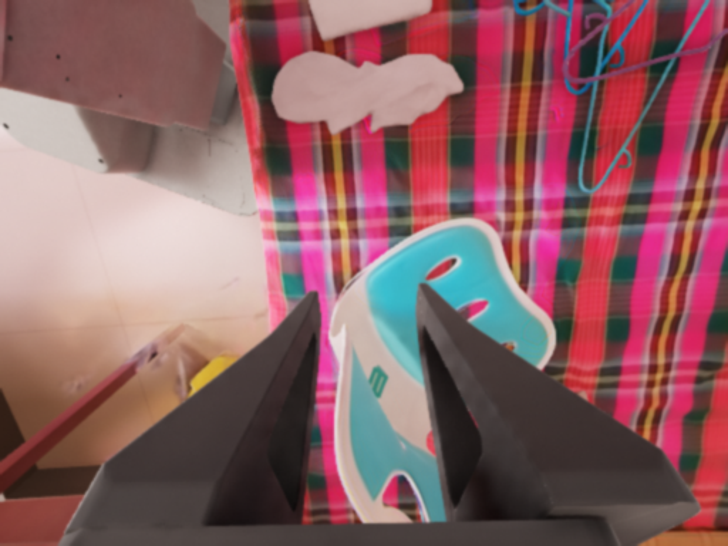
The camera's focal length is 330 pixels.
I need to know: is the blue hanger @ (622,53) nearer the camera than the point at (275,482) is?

No.

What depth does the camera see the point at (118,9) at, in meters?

0.36 meters.

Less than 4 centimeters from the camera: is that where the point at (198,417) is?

No.

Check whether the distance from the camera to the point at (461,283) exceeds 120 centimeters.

No.

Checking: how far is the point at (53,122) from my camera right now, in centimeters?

61 centimeters.

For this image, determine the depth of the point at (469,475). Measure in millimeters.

86 millimeters.

